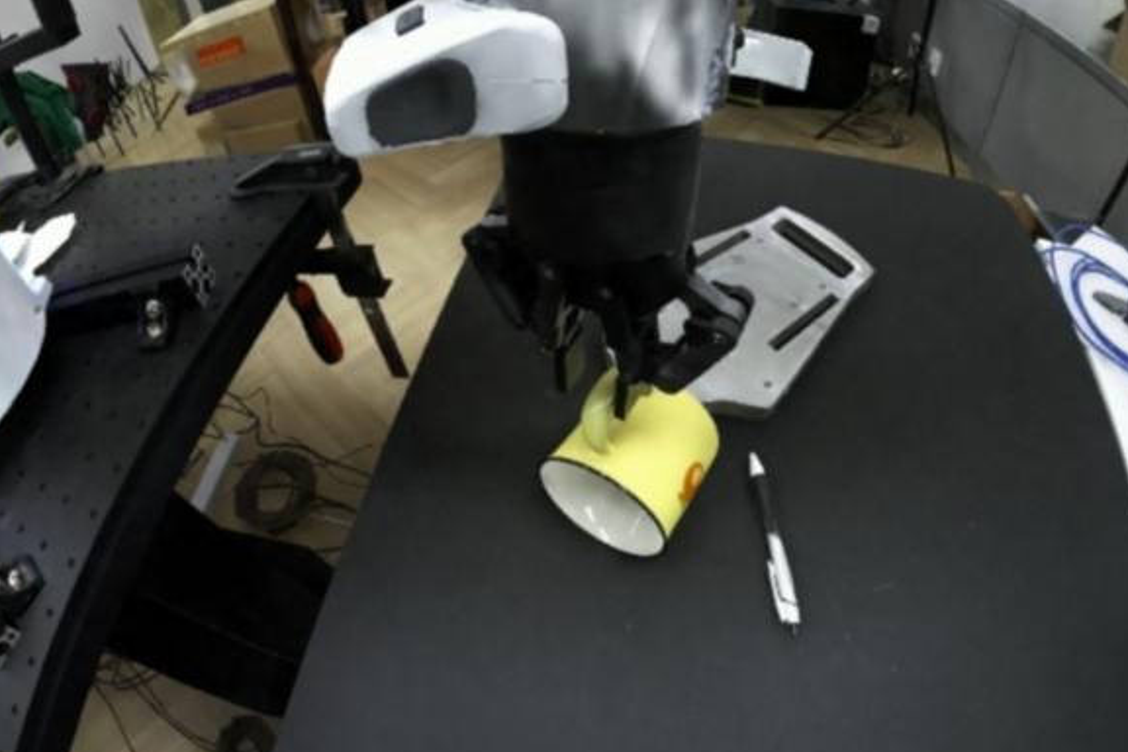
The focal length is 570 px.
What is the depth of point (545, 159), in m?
0.168
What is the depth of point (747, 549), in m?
0.356
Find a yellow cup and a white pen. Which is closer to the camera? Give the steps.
Yellow cup: pixel (619, 480), depth ≈ 30.1 cm
White pen: pixel (764, 504), depth ≈ 36.5 cm
Comparison: 30.1 < 36.5
Closer: yellow cup
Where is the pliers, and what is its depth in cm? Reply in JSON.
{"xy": [1113, 304], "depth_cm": 46.8}
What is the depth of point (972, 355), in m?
0.436
